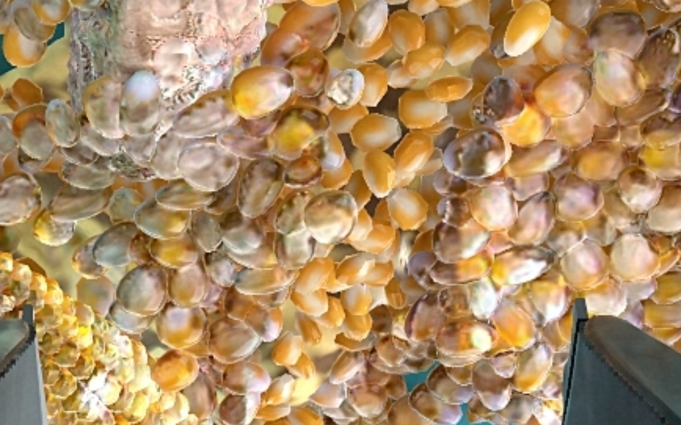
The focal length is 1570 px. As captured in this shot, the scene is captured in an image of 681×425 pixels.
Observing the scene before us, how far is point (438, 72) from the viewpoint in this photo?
0.959ft

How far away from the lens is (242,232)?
28.6 centimetres

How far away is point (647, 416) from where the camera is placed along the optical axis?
0.347 feet

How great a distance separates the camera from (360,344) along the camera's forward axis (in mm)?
327

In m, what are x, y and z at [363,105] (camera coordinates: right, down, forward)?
(0.004, -0.019, 0.287)

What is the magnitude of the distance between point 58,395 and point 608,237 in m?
0.109

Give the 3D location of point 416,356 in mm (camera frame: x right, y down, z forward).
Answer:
(16, 30, 325)

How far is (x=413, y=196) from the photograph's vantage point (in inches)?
11.66

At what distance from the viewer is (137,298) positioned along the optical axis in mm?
296

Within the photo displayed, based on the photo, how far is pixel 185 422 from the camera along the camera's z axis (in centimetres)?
31.9

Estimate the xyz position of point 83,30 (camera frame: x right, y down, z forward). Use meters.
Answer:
(-0.044, -0.032, 0.270)

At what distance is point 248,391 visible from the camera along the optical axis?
0.317m

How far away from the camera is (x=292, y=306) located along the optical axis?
12.74 inches
